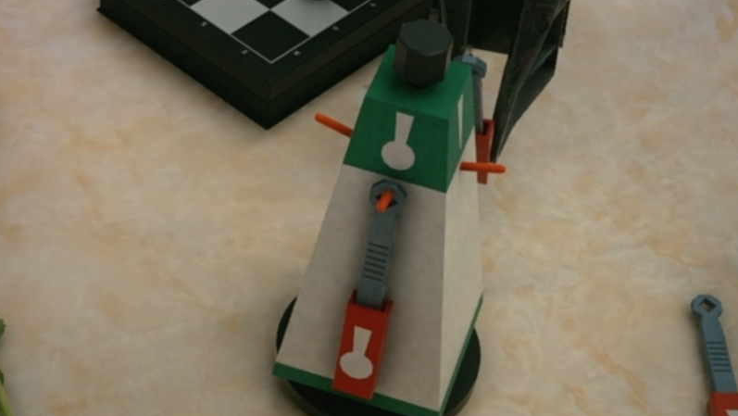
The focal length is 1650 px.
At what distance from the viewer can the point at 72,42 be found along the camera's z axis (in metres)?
1.069

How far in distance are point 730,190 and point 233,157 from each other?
1.012ft

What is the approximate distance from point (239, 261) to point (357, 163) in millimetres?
196

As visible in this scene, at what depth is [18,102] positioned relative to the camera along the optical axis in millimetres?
1025

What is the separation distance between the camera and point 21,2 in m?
1.092

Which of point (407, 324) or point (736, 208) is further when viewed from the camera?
point (736, 208)

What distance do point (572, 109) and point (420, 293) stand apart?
0.300m

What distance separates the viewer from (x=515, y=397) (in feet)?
2.951

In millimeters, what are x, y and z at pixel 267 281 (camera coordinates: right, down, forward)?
(-58, 42, 941)

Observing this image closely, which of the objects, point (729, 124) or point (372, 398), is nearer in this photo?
point (372, 398)

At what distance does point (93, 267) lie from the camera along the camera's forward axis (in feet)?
3.074

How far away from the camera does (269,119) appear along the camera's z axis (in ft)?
3.371

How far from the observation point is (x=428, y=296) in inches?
31.78

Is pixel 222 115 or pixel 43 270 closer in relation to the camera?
pixel 43 270

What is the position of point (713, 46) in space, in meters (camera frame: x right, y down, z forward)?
(0.234, -0.110, 1.126)

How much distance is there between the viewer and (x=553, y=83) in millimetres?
1084

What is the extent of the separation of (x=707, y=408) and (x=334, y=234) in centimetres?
24.5

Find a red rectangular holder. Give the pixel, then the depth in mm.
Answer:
(356, 368), 831 mm
